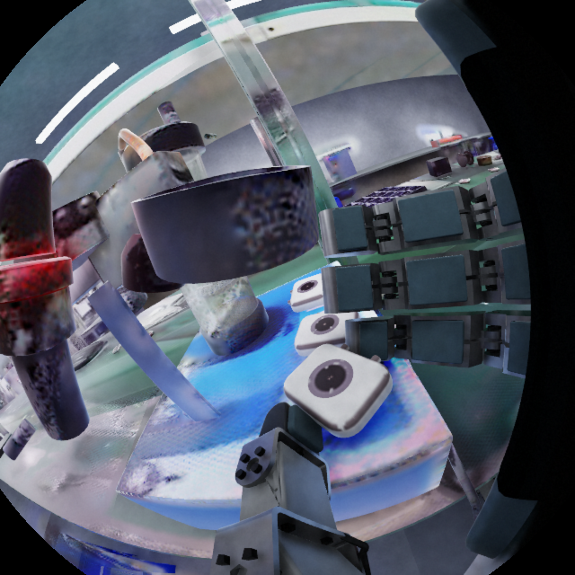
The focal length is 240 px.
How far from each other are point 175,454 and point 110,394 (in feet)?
2.082

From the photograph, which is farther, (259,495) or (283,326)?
(283,326)

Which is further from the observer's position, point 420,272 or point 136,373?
point 136,373

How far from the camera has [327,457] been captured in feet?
0.334

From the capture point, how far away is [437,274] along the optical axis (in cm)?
9.9

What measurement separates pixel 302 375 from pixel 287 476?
0.204 ft

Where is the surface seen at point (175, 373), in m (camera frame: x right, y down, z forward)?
(-0.073, 0.056, 0.139)

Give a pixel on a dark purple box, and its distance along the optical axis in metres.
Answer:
(444,164), 0.951 metres

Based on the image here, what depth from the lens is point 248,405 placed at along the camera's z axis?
0.159 m

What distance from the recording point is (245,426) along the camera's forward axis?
0.142 m

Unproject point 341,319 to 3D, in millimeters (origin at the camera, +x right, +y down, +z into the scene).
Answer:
(41, 24, 180)

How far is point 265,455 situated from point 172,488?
0.353 feet

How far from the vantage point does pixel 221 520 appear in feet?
0.395

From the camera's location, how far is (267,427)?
97mm

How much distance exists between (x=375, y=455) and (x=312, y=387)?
49 millimetres

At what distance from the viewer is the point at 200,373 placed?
220mm

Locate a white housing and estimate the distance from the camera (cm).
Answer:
(318, 391), 10.8 cm

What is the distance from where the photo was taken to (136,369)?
61.0cm

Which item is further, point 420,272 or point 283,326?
point 283,326
